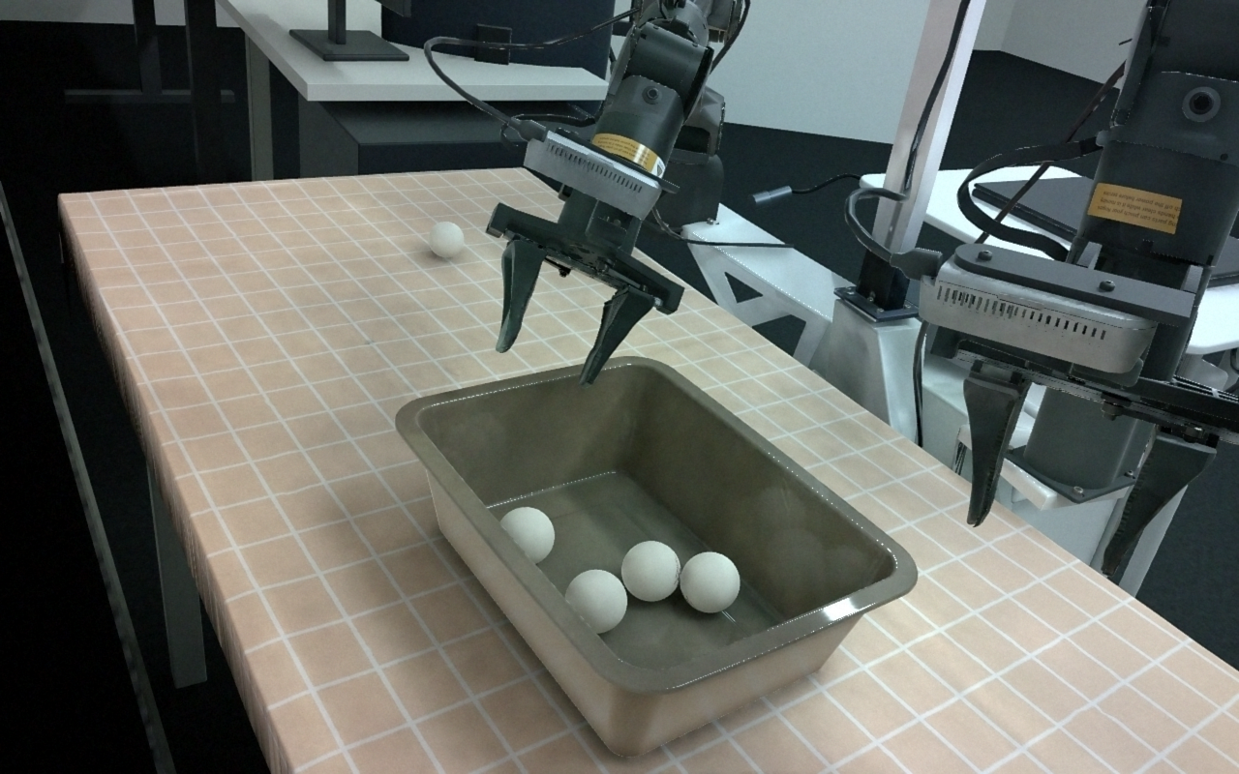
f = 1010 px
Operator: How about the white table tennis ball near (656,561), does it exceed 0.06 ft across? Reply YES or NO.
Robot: YES
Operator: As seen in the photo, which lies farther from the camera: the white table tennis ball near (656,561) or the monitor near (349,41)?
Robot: monitor
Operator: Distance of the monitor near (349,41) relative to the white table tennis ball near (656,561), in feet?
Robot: 5.3
